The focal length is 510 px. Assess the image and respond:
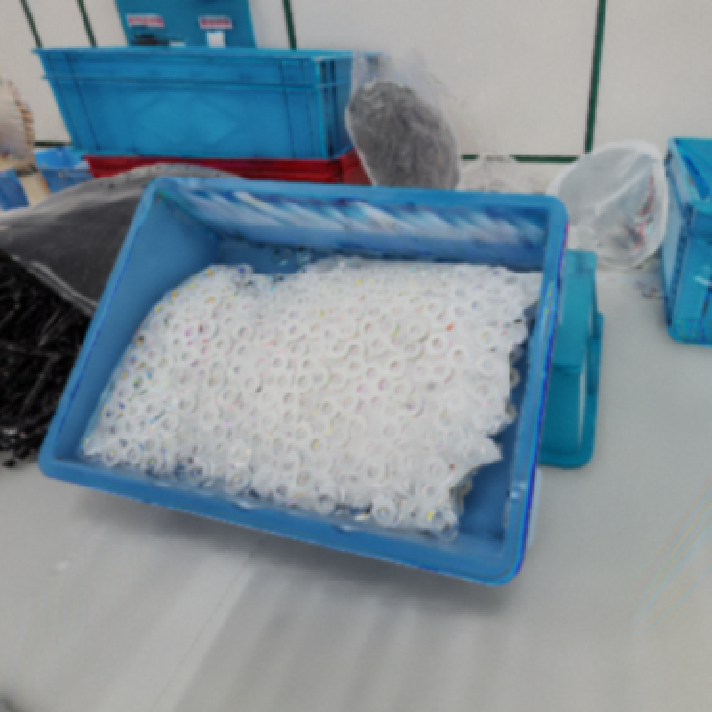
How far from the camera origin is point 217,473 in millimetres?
275

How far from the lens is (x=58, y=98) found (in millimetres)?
688

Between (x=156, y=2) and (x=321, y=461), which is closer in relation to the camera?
(x=321, y=461)

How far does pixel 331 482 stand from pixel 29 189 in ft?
2.451

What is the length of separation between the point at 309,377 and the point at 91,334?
0.405ft

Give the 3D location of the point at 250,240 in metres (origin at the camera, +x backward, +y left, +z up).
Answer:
(-0.366, 0.067, 0.078)

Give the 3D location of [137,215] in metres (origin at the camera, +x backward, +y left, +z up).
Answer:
(-0.324, 0.120, 0.081)

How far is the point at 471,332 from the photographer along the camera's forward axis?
252mm

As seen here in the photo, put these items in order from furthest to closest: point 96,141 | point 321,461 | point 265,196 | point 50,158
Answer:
point 50,158 > point 96,141 > point 265,196 > point 321,461

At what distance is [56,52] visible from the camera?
648mm

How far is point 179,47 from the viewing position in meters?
0.840

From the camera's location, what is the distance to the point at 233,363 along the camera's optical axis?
0.293 metres

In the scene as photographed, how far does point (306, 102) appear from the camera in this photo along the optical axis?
0.585m

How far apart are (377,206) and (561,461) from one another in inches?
7.11

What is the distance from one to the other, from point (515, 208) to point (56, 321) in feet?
1.291

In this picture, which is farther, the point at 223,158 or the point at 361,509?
the point at 223,158

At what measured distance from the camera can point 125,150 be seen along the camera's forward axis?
699 mm

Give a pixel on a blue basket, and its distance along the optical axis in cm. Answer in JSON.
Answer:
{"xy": [235, 231], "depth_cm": 35.8}
